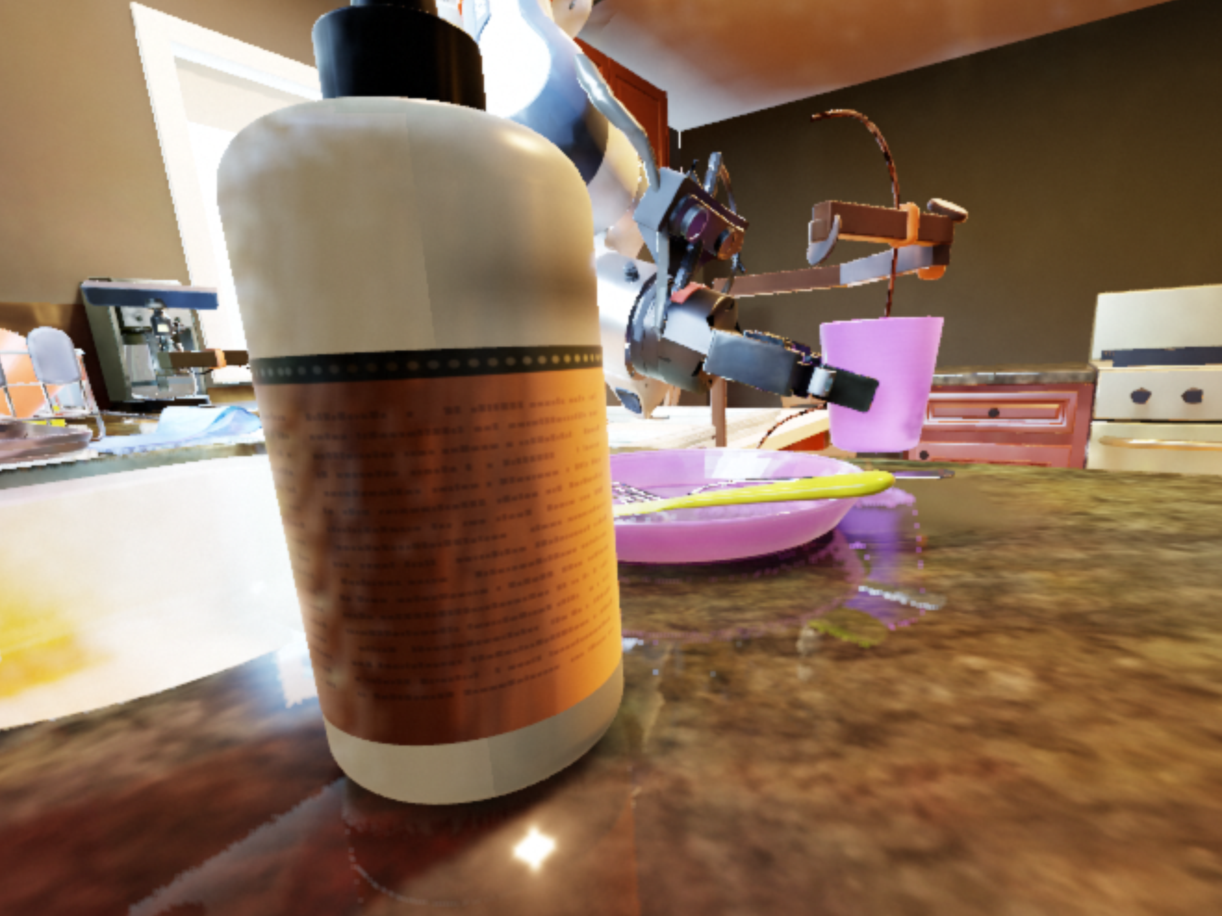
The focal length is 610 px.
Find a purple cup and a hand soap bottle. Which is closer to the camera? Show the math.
Purple cup: at (850, 345), depth ~ 38.1 cm
Hand soap bottle: at (425, 445), depth ~ 9.8 cm
Compare the depths: 9.8 < 38.1
Closer: hand soap bottle
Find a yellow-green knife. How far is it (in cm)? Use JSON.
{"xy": [755, 496], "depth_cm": 26.3}
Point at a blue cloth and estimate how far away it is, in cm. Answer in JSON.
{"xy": [197, 425], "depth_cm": 86.1}
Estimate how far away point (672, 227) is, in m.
0.401
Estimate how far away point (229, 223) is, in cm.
9.7
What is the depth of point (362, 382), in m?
0.095
